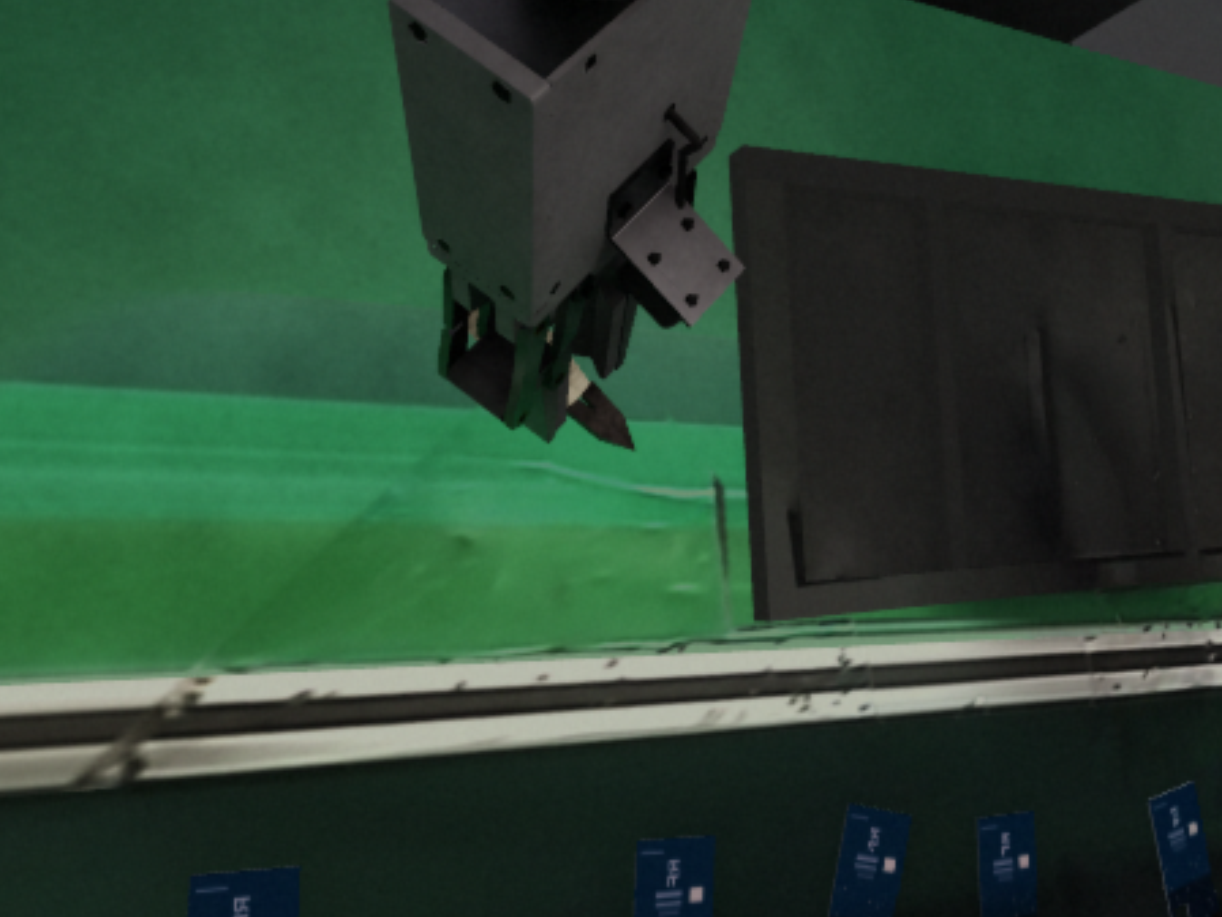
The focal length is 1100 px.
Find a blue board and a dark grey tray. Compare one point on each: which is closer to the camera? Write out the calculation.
Blue board: pixel (1008, 866), depth ≈ 55.1 cm
Dark grey tray: pixel (1128, 417), depth ≈ 62.0 cm
Compare the depths: 55.1 < 62.0
Answer: blue board
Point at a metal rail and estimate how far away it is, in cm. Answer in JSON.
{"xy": [444, 725], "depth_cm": 43.4}
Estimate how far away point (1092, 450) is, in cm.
60.5
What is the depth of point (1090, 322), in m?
0.614
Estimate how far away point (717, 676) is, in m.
0.490
